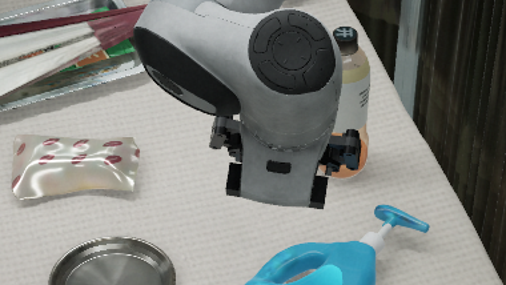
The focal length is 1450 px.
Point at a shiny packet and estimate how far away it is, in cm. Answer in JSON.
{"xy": [60, 160], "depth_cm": 175.1}
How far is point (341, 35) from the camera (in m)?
1.673
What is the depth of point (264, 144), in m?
1.274
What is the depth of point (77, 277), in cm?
167.0
